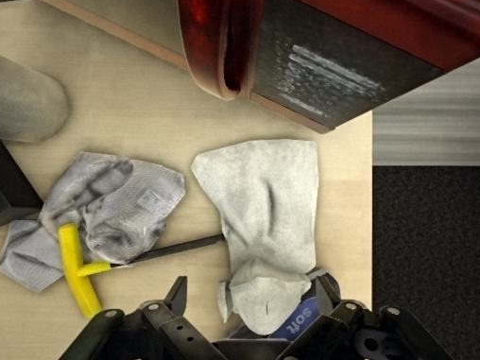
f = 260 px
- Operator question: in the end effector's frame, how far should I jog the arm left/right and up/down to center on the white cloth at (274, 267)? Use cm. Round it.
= 3 to the right / 5 down
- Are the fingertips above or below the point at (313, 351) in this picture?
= above
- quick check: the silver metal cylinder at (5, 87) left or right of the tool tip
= left
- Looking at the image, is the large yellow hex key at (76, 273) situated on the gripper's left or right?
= left
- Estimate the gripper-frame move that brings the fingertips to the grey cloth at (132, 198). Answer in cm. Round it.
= 15 to the left / 4 up / 15 forward
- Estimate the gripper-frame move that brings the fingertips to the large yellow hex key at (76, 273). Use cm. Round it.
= 23 to the left / 6 down / 16 forward
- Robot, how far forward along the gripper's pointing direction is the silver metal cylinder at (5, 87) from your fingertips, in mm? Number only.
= 88
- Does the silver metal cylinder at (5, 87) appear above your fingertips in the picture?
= yes
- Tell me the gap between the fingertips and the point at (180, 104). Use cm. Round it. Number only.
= 28
